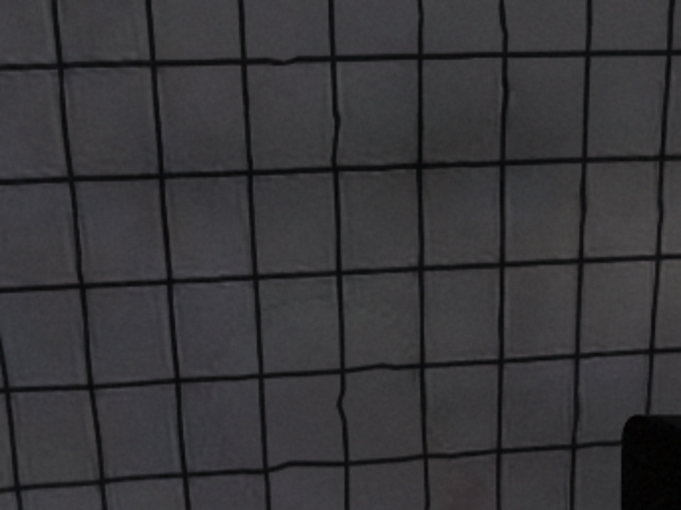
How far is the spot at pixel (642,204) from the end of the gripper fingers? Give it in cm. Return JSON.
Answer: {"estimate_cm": 25.2}
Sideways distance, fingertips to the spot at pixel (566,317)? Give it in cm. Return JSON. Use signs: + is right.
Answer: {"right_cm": 13.3}
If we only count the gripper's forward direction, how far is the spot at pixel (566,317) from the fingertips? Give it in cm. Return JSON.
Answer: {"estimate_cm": 18.9}
